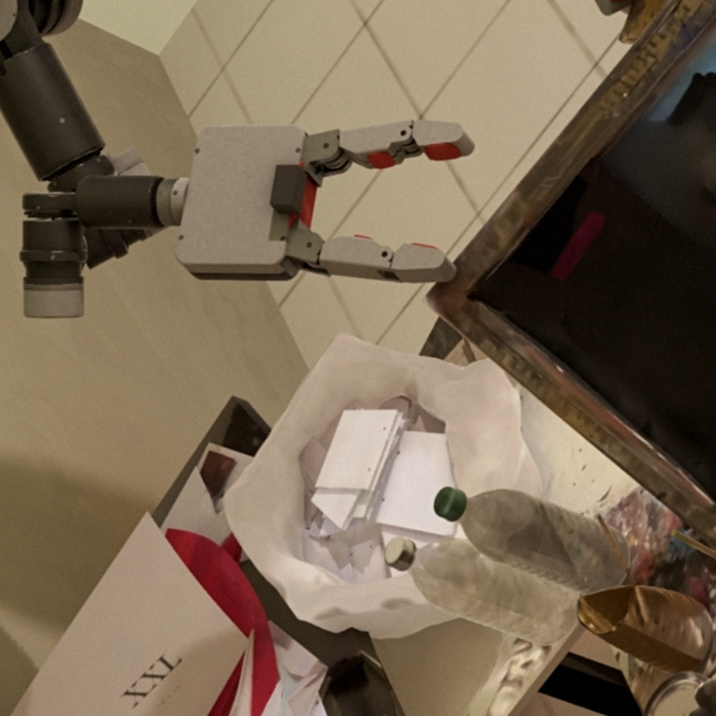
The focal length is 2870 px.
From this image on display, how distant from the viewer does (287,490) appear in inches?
121.45

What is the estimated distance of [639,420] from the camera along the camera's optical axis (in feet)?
8.761

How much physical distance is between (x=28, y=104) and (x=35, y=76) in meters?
0.030

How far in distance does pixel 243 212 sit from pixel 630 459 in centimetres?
42.9

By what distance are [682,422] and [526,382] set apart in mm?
149

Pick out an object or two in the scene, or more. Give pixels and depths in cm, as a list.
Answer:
- brown cup (645, 624): 264.5 cm

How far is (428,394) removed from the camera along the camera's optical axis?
3.050 m

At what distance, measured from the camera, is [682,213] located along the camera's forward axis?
8.585 ft

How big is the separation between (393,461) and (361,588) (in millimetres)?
153

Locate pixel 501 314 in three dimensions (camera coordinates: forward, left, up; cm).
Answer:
(267.1, -13.3, 4.0)

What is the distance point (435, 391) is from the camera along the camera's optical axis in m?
3.030

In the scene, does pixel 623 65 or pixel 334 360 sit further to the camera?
pixel 334 360

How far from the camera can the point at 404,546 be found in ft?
9.013

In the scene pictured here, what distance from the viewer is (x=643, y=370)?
104.80 inches

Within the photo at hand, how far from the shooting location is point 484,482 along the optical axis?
2.887 meters

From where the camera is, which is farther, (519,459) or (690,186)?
(519,459)

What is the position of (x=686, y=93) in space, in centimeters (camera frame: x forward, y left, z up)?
(258.8, -29.6, 23.8)
